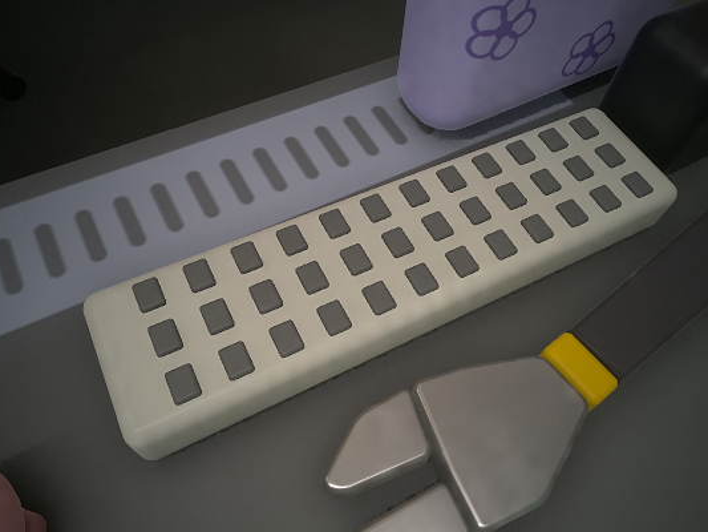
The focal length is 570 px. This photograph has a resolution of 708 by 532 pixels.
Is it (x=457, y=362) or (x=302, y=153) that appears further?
(x=302, y=153)

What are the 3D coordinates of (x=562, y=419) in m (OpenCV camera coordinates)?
(0.048, 0.035, 0.130)

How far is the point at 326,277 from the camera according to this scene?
0.139 meters

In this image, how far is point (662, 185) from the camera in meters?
0.161

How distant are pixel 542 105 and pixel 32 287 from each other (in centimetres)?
17.2

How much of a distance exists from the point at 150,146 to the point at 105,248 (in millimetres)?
39

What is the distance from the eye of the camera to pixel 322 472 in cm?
13.4

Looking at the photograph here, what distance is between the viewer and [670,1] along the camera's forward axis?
181mm

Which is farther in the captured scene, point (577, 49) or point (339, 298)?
point (577, 49)

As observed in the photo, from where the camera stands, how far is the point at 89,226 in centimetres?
16.5

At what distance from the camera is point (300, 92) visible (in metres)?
0.199

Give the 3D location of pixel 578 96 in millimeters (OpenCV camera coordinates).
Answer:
(82, -62, 206)

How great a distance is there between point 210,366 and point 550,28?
0.423ft

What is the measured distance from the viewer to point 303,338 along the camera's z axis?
13.1 cm

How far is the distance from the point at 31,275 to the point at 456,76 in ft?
0.423

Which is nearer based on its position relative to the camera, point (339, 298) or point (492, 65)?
point (339, 298)

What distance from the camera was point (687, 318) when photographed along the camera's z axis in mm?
145
